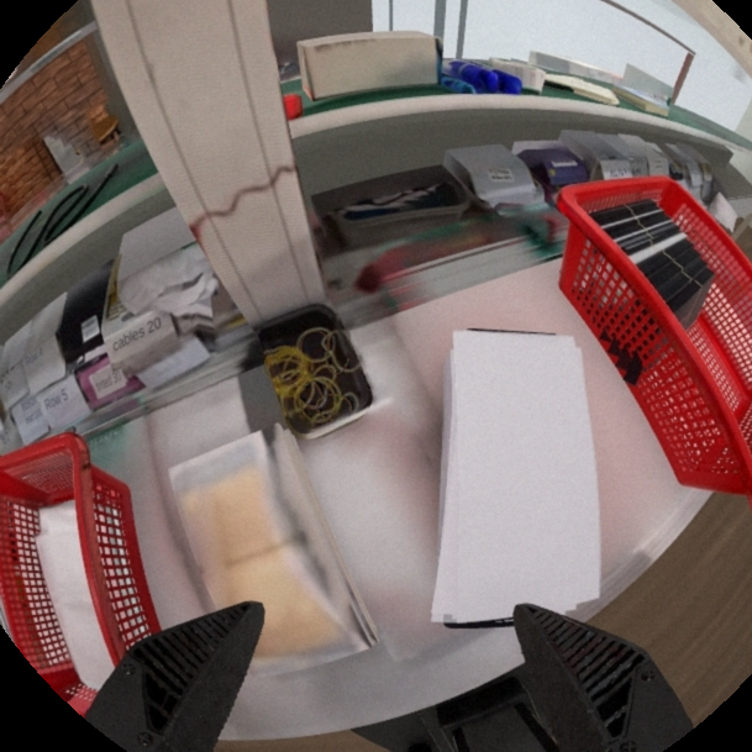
Move the end effector until it points at the red basket at (x=668, y=438) — how far in each direction, sideways and vertical? (Unit: inches) A rough figure will do.

10 inches right / 0 inches up

Looking through the wrist camera, do I go up or down to face the point at (x=379, y=88) head-on?

up

Tell me the distance from the viewpoint to the beige box at (x=351, y=66). (Unit: inches) A rough figure will do.

6 inches

I need to know which of the black tray at (x=295, y=321) and the point at (x=434, y=41) is closer to the gripper fingertips.

the black tray at (x=295, y=321)

Alignment to the beige box at (x=351, y=66), two components please: lateral and vertical. (Unit: inches) A rough figure will do.

1 inch left / 11 inches up

